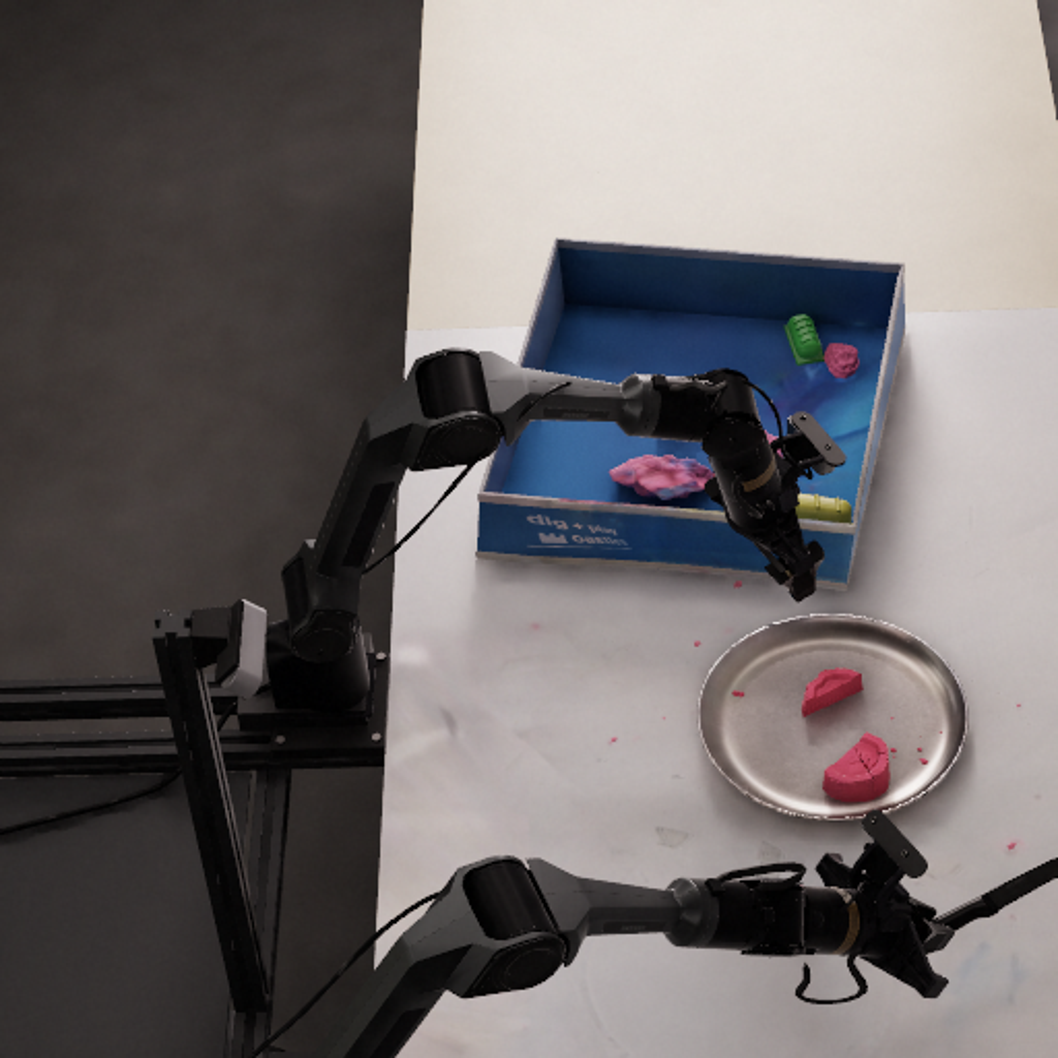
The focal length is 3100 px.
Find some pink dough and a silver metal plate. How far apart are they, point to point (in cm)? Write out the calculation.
Pink dough: pixel (848, 680), depth ≈ 301.7 cm
Silver metal plate: pixel (759, 742), depth ≈ 300.0 cm
Difference in the image plane ≈ 10.6 cm
Depth difference = 301.7 - 300.0 = 1.7 cm
Distance = sqrt(difference in the image plane^2 + depth difference^2) = sqrt(10.6^2 + 1.7^2) = 10.7 cm
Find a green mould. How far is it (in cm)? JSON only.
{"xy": [808, 344], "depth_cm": 334.9}
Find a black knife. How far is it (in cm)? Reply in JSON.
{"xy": [1003, 893], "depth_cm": 276.5}
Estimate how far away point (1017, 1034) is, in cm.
275.7
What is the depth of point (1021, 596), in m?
3.114
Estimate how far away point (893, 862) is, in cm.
262.6
